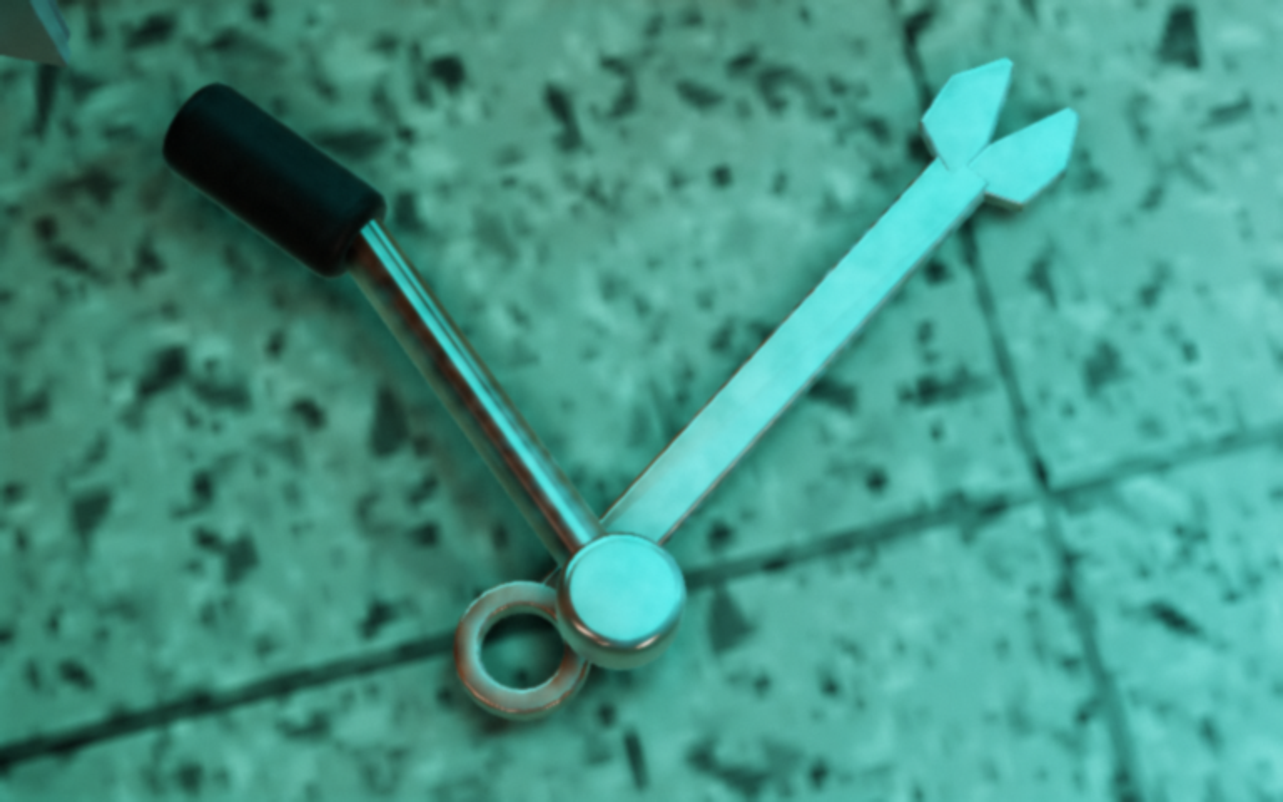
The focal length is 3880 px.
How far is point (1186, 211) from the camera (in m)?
0.82
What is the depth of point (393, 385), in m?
0.81
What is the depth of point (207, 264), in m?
0.82
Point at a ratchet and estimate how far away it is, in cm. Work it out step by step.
Position in the image: (633, 578)
Edges: (198, 90), (667, 648)
Apparent size = sqrt((667 - 198)^2 + (648 - 90)^2) = 729 px
Real size: about 15.3 cm
Distance from the camera = focal length * real size / apparent size = 3880 * 15.3 / 729 = 81.4 cm
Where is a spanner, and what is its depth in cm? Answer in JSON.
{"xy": [887, 266], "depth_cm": 80.9}
